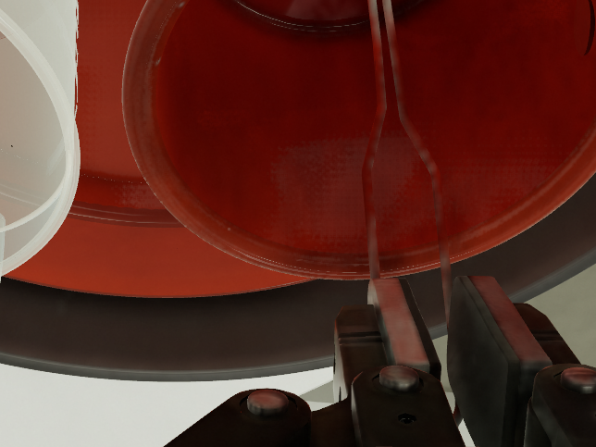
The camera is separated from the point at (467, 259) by 0.292 m.
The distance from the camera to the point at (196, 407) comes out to 0.418 m.
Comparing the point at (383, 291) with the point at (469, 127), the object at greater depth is the point at (469, 127).
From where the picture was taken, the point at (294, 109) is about 0.223 m away.
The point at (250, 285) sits 0.297 m from the camera.
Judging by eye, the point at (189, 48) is 0.204 m from the camera.
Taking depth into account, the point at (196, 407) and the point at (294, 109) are 0.230 m apart.
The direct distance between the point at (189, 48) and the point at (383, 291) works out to 0.079 m.
